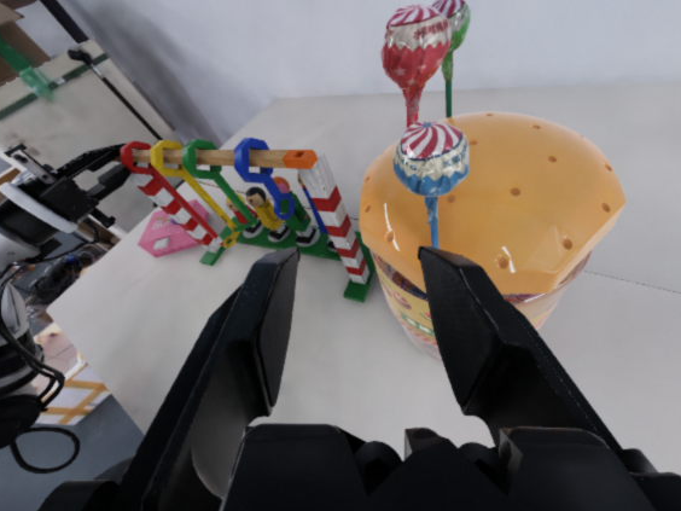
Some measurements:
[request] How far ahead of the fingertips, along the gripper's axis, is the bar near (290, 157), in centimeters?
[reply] The bar near (290, 157) is 12.5 cm ahead.
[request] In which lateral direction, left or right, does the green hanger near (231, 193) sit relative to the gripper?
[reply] left
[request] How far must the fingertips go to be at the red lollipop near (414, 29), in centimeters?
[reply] Something like 8.2 cm.
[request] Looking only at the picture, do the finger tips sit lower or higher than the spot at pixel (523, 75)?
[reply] In the picture, the finger tips appear lower than the spot at pixel (523, 75).
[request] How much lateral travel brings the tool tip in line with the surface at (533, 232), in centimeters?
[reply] It's 8.3 cm right.
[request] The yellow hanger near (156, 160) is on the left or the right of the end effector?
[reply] Left for the yellow hanger near (156, 160).
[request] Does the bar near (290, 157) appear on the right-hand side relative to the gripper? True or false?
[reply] False
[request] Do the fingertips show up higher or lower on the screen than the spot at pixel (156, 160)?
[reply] The fingertips are lower in the image.
